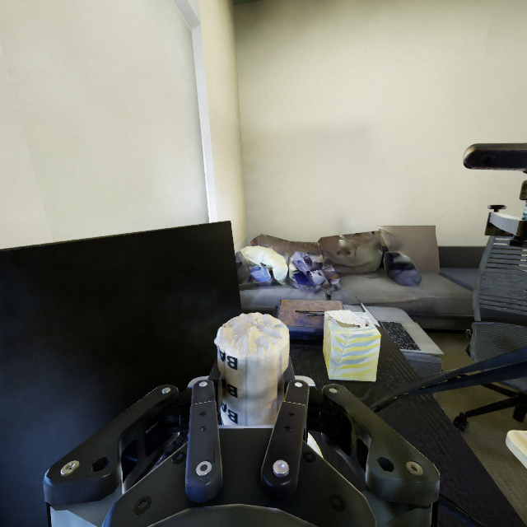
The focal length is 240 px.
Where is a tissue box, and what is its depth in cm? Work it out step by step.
Position in the image: (345, 333)
Edges: (349, 380), (353, 312)
Span in the image = √((353 - 349)² + (380 - 312)²) = 68 px
True span ≈ 16.5 cm
Depth = focal length · true span / span in the image = 240 · 16.5 / 68 = 58.2 cm
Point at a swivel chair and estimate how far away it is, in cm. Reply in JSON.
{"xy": [478, 278], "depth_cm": 144.1}
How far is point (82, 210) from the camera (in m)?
0.74
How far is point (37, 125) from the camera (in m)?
0.62
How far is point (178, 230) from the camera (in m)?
0.37
